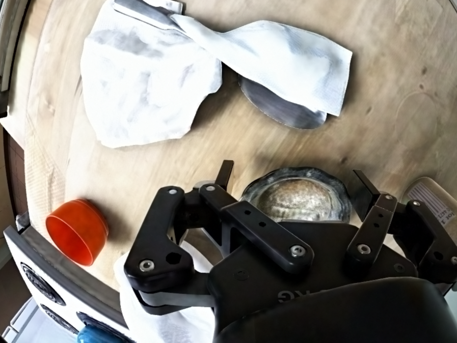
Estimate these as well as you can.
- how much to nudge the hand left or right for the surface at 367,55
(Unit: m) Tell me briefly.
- Around 0.055 metres to the right.
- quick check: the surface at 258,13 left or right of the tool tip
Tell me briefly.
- Hmm, left.
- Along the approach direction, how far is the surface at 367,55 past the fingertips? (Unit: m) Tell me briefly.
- Approx. 0.007 metres.
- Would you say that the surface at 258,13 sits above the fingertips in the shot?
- Yes.
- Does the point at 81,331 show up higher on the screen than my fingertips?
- No.
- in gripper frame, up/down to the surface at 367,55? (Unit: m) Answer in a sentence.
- Shift 0.090 metres up to line up.
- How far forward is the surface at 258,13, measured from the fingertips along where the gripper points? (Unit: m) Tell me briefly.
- 0.007 metres.
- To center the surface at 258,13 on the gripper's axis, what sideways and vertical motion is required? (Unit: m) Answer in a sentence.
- Move the gripper 0.027 metres to the left and 0.114 metres up.
